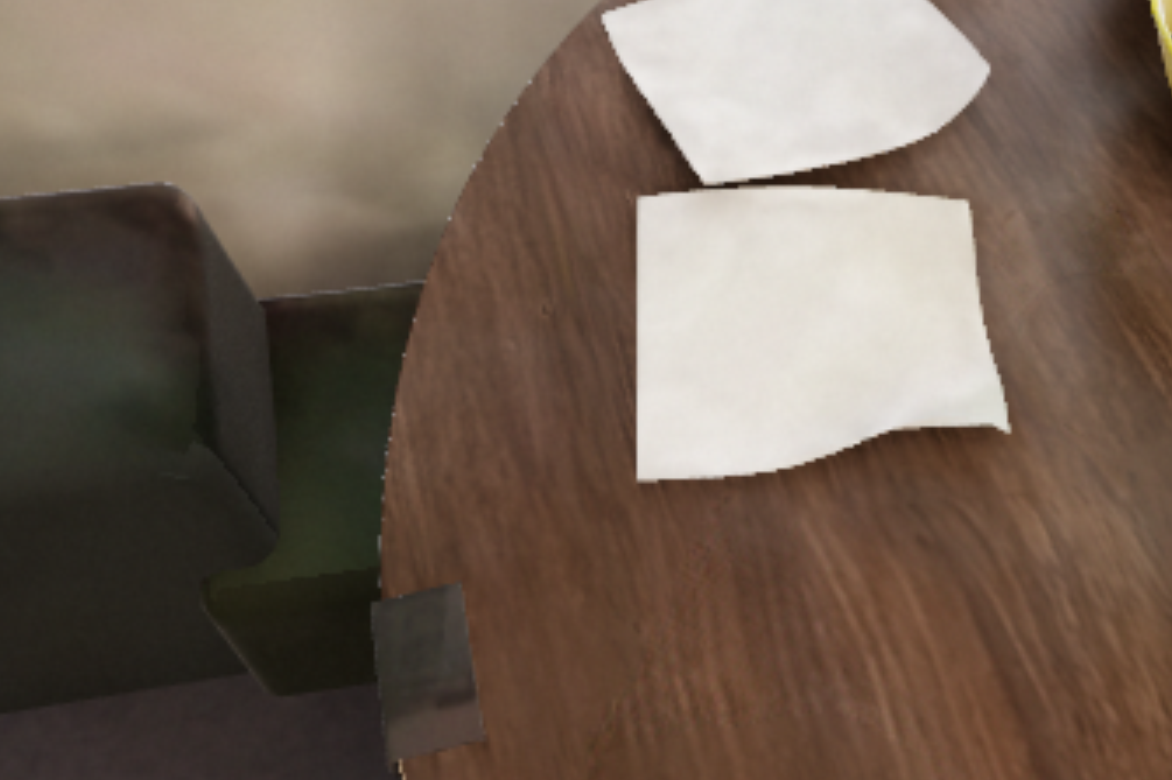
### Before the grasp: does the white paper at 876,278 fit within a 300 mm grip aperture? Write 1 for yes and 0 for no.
1

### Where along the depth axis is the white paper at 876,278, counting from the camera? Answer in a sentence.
The white paper at 876,278 is at a depth of 476 mm.

